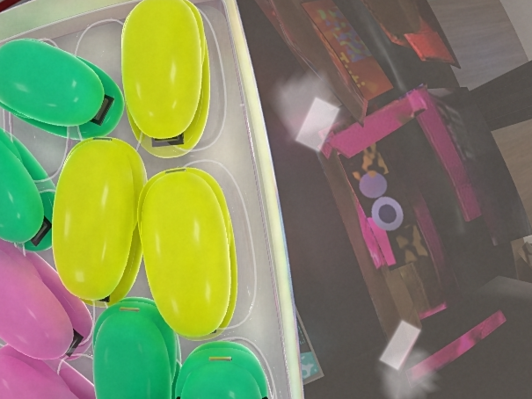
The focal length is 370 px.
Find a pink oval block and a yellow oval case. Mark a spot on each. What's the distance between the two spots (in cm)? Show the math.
Pink oval block: at (7, 305), depth ≈ 10.3 cm
Yellow oval case: at (167, 232), depth ≈ 10.5 cm
Difference in the image plane ≈ 6.1 cm
Depth difference = 10.5 - 10.3 = 0.2 cm
Distance = sqrt(difference in the image plane^2 + depth difference^2) = sqrt(6.1^2 + 0.2^2) = 6.1 cm
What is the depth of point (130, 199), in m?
0.11
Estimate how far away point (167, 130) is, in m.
0.11
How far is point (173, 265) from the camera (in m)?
0.10
